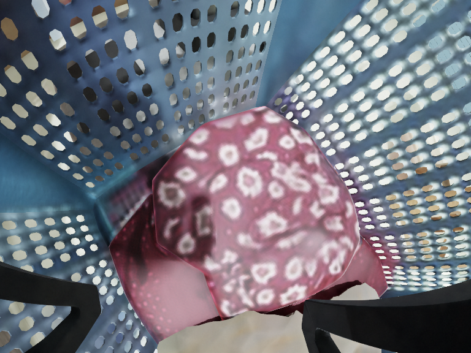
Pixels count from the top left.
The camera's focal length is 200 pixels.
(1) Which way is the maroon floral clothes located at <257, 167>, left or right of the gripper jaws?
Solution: right
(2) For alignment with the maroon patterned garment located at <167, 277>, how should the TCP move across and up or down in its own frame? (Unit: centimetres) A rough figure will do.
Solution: 6 centimetres to the left, 4 centimetres down
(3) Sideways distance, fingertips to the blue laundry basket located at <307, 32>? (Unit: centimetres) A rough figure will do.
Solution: 9 centimetres to the right
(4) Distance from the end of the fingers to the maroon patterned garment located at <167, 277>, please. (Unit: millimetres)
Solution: 157 millimetres
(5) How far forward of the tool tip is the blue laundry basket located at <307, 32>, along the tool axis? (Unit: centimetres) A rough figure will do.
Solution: 7 centimetres
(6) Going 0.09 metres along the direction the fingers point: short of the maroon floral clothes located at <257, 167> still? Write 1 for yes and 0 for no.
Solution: 1
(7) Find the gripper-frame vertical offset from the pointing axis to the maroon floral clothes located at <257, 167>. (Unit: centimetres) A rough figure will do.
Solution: 9 centimetres up
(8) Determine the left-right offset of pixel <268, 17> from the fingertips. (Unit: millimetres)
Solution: 49 millimetres to the right
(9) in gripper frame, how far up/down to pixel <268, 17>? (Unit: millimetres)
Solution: 218 millimetres up
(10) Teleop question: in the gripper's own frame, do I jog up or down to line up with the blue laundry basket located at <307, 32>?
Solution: up
